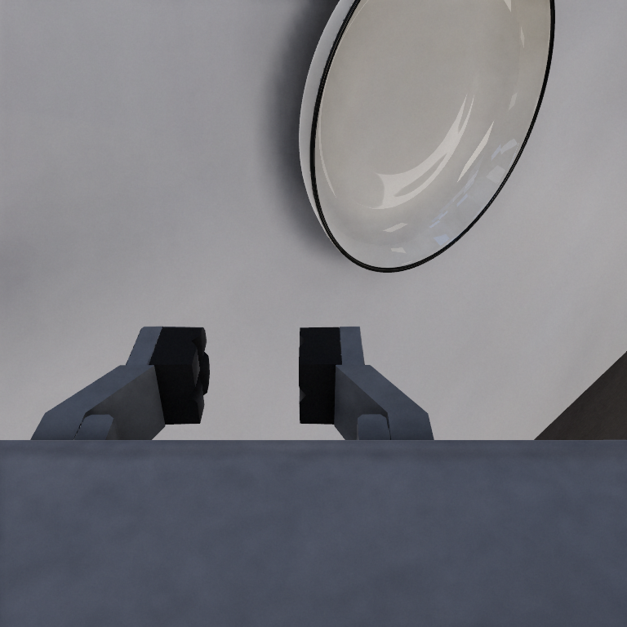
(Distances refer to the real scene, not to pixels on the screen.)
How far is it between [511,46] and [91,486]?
13.77 inches

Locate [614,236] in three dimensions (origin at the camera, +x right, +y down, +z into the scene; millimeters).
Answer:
(324, -83, 646)

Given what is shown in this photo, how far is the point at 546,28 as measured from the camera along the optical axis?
1.105 feet

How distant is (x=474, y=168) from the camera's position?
1.258ft

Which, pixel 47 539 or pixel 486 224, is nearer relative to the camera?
pixel 47 539

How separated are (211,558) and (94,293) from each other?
0.686ft

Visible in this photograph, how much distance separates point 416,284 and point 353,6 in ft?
0.751

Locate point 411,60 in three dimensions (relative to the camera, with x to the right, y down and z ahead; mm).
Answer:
(51, -131, 311)

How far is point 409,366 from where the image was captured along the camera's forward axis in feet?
1.604

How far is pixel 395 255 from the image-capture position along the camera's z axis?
0.357 metres

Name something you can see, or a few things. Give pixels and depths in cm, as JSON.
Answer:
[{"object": "white plate", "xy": [386, 90], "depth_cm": 31.0}]

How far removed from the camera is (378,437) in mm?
110

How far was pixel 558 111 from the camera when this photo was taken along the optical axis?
0.449m

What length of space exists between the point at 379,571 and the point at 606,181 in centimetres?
57.6

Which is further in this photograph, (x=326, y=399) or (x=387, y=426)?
(x=326, y=399)

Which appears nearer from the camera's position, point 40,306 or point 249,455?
point 249,455

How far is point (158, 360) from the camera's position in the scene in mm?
132

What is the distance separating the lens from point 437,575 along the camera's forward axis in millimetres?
79
